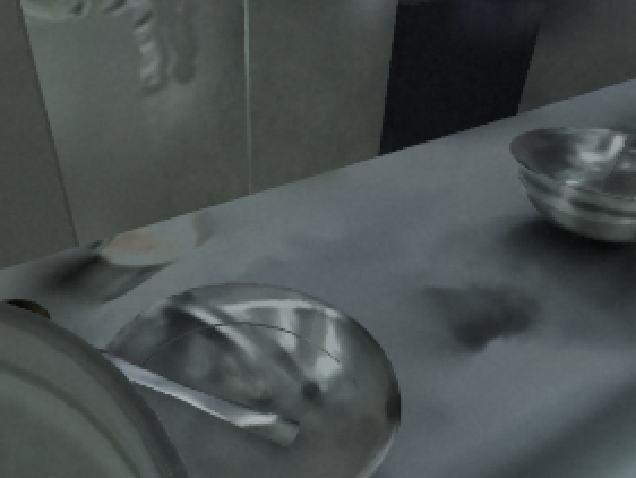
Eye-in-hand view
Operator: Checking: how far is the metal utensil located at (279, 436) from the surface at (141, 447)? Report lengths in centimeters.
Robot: The distance is about 31.5 cm.
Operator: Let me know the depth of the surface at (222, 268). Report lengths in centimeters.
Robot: 67.0 cm or so.
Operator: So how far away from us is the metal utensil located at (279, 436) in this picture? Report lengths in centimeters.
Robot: The camera is 40.9 cm from the metal utensil located at (279, 436).
